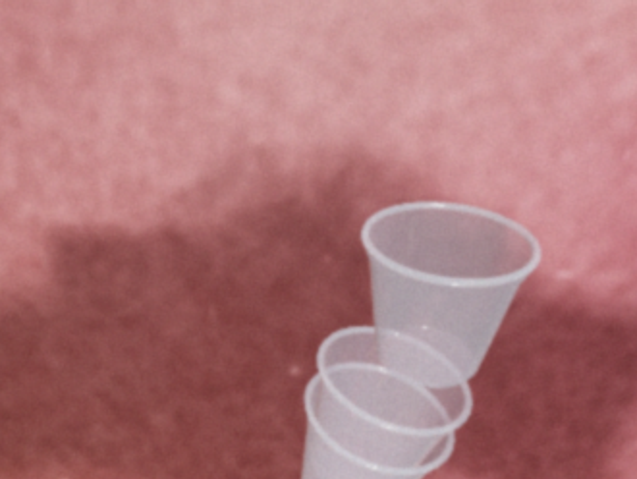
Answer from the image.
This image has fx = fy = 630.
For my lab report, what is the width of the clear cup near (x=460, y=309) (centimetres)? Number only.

3.4

